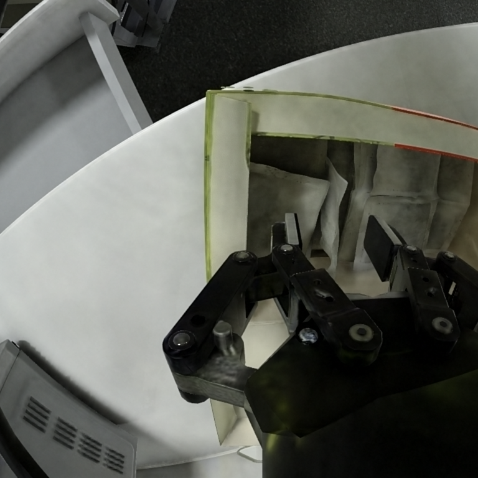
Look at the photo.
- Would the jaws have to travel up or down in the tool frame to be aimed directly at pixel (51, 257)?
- down
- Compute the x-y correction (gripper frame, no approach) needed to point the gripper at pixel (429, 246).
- 12.3 cm right; 5.9 cm down
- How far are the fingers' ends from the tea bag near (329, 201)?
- 2.6 cm
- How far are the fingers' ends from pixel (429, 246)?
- 15.5 cm
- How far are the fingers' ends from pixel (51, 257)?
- 28.1 cm
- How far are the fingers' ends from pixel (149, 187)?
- 16.5 cm
